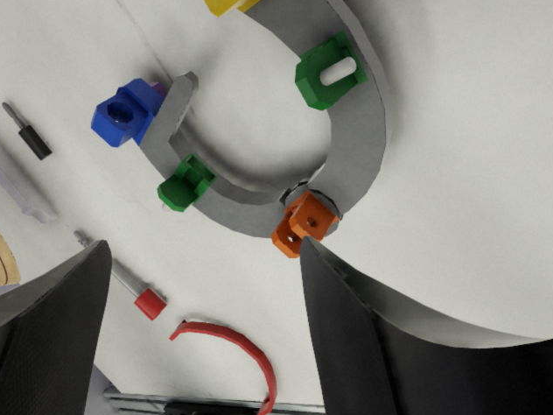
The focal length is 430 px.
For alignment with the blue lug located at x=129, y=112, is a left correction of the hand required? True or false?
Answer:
True.
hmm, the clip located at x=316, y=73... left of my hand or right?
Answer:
Right.
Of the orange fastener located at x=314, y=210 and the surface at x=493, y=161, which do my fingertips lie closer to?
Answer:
The orange fastener located at x=314, y=210.
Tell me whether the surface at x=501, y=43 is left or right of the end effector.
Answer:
Right.
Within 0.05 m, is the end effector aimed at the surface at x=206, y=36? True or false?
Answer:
True.
